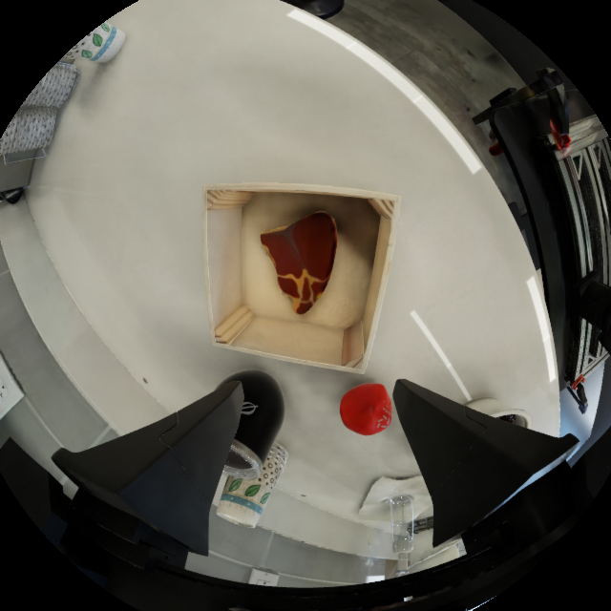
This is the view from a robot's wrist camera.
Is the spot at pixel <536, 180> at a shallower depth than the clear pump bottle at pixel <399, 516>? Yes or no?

yes

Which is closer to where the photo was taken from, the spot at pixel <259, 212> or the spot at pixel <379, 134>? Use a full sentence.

Looking at the spot at pixel <259, 212> and the spot at pixel <379, 134>, what sits nearer the lens is the spot at pixel <379, 134>.

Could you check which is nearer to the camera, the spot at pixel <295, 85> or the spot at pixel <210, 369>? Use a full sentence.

Depth-wise, of the spot at pixel <295, 85> and the spot at pixel <210, 369>, the nearer is the spot at pixel <295, 85>.

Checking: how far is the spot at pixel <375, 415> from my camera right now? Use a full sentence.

The distance between the camera and the spot at pixel <375, 415> comes out to 21.8 cm.

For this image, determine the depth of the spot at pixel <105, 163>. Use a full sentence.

Relative to the camera, the spot at pixel <105, 163> sits at a depth of 20.6 cm.

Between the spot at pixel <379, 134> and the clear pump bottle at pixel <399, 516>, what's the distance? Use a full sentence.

The 3D distance between the spot at pixel <379, 134> and the clear pump bottle at pixel <399, 516> comes to 61.1 cm.

